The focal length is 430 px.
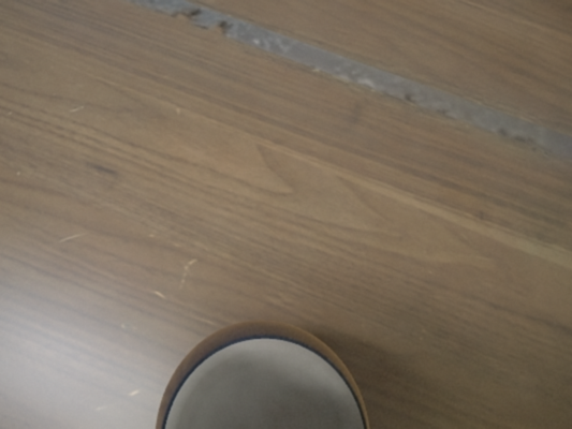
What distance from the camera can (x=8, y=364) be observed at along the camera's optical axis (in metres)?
0.226

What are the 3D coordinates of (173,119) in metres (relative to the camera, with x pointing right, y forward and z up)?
(-0.075, 0.282, 0.063)

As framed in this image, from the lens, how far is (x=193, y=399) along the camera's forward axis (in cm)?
13.4

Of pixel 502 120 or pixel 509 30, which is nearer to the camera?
pixel 502 120

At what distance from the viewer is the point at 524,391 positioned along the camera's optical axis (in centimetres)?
24.5

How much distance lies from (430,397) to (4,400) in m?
0.228

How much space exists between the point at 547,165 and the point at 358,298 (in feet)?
0.518

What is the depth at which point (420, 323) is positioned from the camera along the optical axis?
0.252 meters

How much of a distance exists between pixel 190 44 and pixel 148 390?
0.228m

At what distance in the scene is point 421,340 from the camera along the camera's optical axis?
249 millimetres

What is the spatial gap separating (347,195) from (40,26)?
247 mm

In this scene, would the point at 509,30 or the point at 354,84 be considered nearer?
the point at 354,84

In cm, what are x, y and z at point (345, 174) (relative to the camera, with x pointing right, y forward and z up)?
(3.8, 27.9, 2.6)

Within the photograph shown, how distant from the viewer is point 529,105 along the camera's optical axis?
308 mm

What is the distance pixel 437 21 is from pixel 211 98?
0.178m

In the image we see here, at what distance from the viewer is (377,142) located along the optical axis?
28.9 centimetres

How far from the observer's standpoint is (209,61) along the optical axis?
29.9cm

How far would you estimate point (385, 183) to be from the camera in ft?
0.916

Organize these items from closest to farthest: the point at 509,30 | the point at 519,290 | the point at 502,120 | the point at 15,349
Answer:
the point at 15,349, the point at 519,290, the point at 502,120, the point at 509,30

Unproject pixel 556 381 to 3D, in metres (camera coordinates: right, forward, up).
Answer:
(0.150, 0.248, -0.093)

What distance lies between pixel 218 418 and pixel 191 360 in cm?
2.1

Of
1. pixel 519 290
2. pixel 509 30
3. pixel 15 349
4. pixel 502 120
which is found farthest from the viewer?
pixel 509 30

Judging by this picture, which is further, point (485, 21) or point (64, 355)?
point (485, 21)
